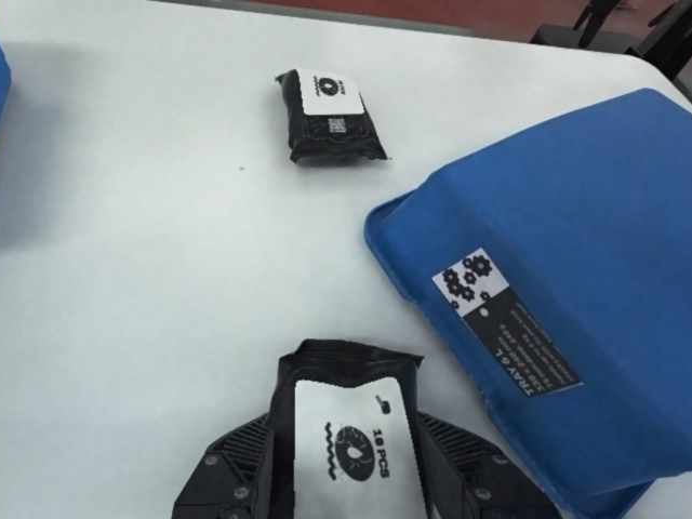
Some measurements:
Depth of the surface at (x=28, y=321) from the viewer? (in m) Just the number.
0.190
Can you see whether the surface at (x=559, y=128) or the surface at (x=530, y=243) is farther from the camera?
surface at (x=559, y=128)
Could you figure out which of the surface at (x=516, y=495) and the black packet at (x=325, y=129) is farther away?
black packet at (x=325, y=129)
